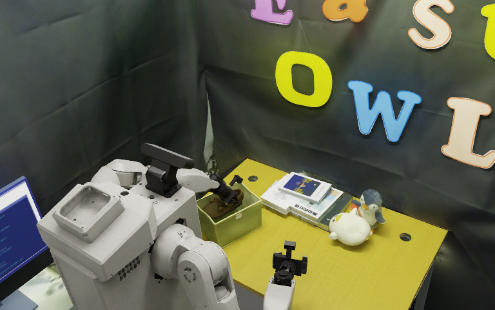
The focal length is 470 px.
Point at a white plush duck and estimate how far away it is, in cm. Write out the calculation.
Position in the image: (345, 232)
Edge pixels: (330, 238), (366, 220)
Apparent size = √((366 - 330)² + (238 - 220)²) = 40 px
True size ≈ 18.6 cm
Depth = focal length × true size / apparent size = 470 × 18.6 / 40 = 218.6 cm
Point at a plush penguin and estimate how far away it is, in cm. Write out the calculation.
Position in the image: (367, 203)
Edge pixels: (360, 197), (382, 224)
Apparent size = √((382 - 360)² + (224 - 197)²) = 35 px
True size ≈ 15.5 cm
Depth = focal length × true size / apparent size = 470 × 15.5 / 35 = 208.1 cm
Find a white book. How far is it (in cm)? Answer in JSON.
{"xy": [283, 205], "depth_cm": 237.0}
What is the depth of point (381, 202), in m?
2.16
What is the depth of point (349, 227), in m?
2.16
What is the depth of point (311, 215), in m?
2.29
